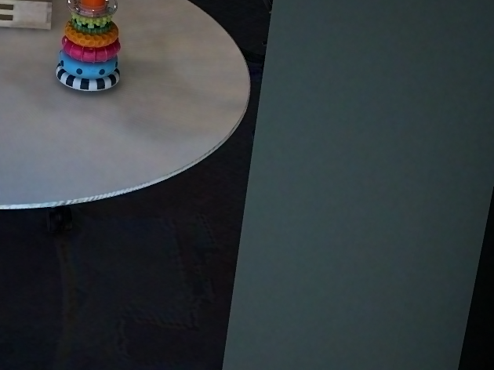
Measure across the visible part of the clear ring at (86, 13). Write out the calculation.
Real span ≈ 8.2 cm
Opposite edges: (66, 7), (117, 7)
Span in pixels = 117 - 66 = 51 px
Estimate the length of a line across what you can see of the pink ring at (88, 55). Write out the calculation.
Real span ≈ 9.1 cm
Opposite edges: (63, 48), (119, 51)
Span in pixels = √((119 - 63)² + (51 - 48)²) = 56 px
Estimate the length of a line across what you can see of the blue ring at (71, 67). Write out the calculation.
Real span ≈ 9.4 cm
Opposite edges: (59, 61), (115, 68)
Span in pixels = √((115 - 59)² + (68 - 61)²) = 56 px
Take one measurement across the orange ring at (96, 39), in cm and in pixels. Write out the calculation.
Real span ≈ 8.7 cm
Opposite edges: (65, 32), (118, 35)
Span in pixels = √((118 - 65)² + (35 - 32)²) = 53 px
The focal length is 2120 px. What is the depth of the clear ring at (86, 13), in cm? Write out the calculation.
Distance = focal length · real span / span in pixels = 2120 · 8.2 / 51 = 340.9 cm
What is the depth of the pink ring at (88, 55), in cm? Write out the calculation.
Distance = focal length · real span / span in pixels = 2120 · 9.1 / 56 = 344.5 cm
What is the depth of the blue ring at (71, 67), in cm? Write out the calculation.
Distance = focal length · real span / span in pixels = 2120 · 9.4 / 56 = 355.9 cm
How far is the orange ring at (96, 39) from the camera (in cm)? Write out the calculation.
Distance = focal length · real span / span in pixels = 2120 · 8.7 / 53 = 348.0 cm
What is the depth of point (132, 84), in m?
3.540
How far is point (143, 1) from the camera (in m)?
3.808
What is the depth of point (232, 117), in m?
3.475
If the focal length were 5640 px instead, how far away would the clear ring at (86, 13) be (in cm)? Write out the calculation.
Distance = focal length · real span / span in pixels = 5640 · 8.2 / 51 = 906.8 cm
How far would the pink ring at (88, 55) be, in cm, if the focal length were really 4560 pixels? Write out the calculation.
Distance = focal length · real span / span in pixels = 4560 · 9.1 / 56 = 741.0 cm
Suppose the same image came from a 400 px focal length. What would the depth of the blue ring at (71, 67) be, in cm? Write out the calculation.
Distance = focal length · real span / span in pixels = 400 · 9.4 / 56 = 67.1 cm
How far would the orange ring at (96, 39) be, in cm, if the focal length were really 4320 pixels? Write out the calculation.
Distance = focal length · real span / span in pixels = 4320 · 8.7 / 53 = 709.1 cm
